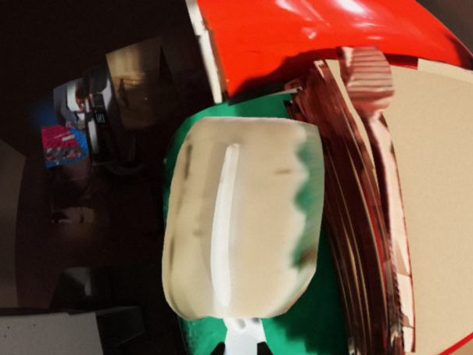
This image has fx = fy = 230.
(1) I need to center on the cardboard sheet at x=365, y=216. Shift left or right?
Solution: Right.
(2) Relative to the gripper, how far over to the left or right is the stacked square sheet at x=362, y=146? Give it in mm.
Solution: 73 millimeters to the right.
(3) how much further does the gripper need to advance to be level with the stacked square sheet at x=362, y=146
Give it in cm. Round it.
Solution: Approximately 6 centimeters.
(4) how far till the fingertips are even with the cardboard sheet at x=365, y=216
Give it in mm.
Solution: Approximately 53 millimeters.
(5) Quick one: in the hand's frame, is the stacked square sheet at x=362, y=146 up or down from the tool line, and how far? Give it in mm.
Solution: 90 millimeters up.
